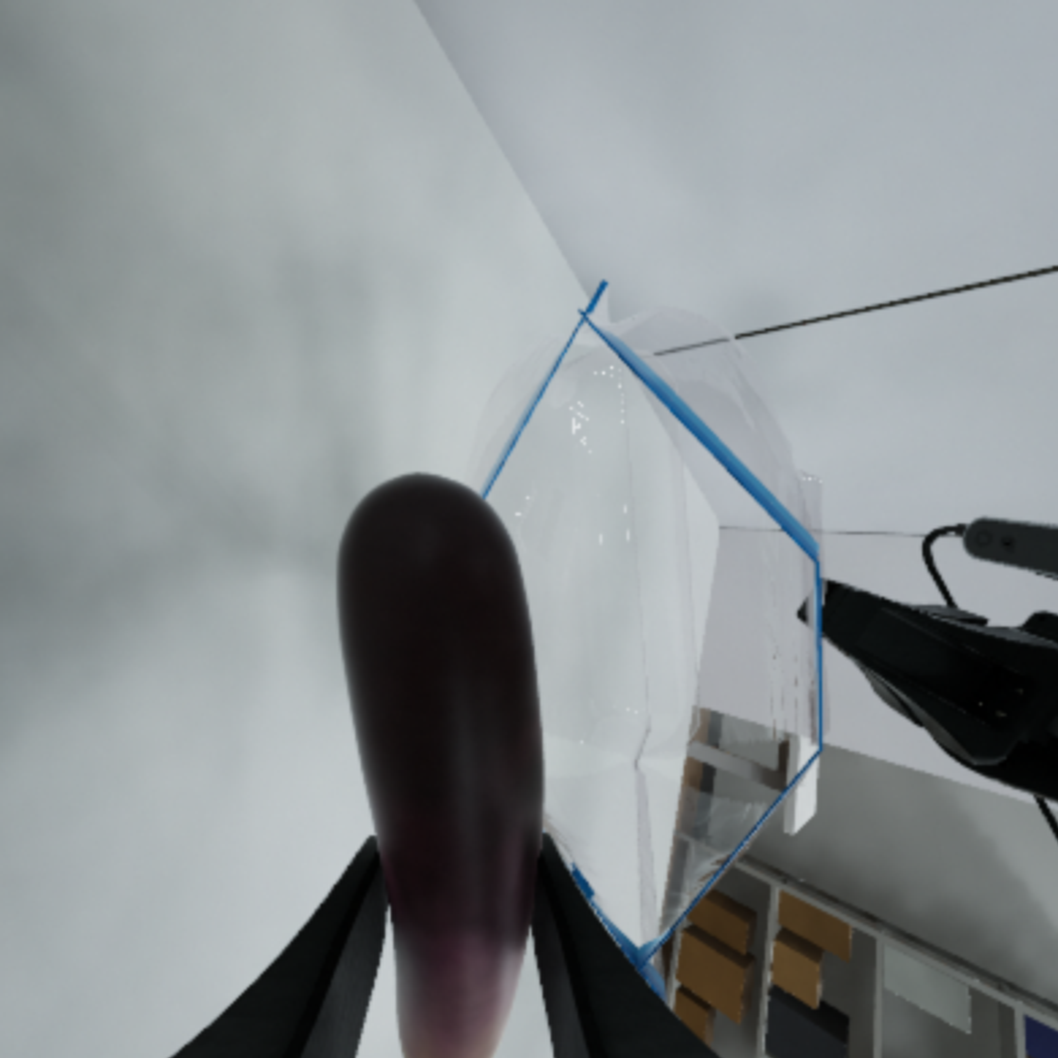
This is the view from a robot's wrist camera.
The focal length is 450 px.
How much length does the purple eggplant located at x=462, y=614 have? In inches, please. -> 5.3 inches.
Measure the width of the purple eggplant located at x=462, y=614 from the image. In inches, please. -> 1.6 inches.
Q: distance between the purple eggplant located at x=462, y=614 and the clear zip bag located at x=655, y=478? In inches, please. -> 11.0 inches.
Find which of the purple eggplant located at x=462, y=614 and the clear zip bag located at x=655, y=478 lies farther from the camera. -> The clear zip bag.
